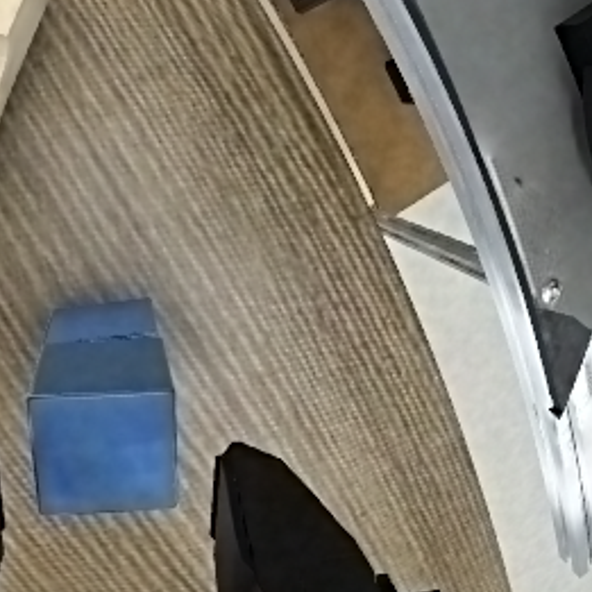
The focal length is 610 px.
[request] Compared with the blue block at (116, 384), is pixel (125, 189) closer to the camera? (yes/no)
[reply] No.
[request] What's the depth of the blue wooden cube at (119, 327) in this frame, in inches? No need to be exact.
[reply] 6
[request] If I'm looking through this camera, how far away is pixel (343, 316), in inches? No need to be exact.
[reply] 7
